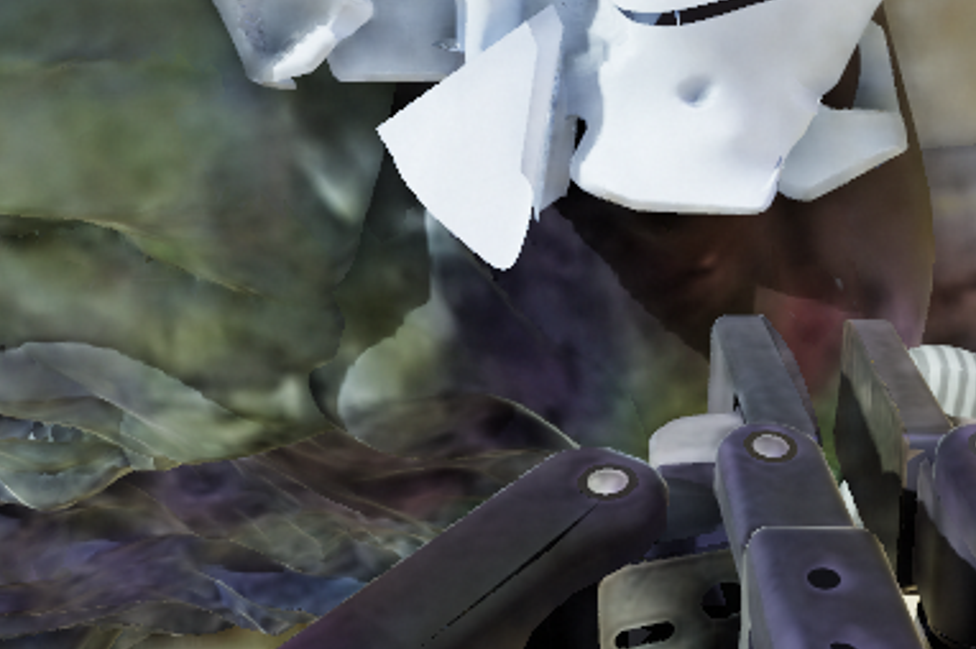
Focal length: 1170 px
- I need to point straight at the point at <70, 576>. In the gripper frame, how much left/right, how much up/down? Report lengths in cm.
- Move 24.6 cm to the left and 22.9 cm down.
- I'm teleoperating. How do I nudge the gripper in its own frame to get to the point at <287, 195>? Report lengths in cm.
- The TCP reaches the point at <287, 195> after a tool-frame translation of 11.0 cm to the left, 2.4 cm down and 15.7 cm forward.
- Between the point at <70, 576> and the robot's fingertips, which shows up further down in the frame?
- In the frame, the point at <70, 576> appears further down.
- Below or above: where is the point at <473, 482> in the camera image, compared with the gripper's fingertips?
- In the camera image, the point at <473, 482> is below the gripper's fingertips.
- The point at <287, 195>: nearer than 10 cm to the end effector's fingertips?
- No.
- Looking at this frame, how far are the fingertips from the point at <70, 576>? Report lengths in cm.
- 43.4 cm.
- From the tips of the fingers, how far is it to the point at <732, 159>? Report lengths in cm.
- 12.4 cm in a straight line.
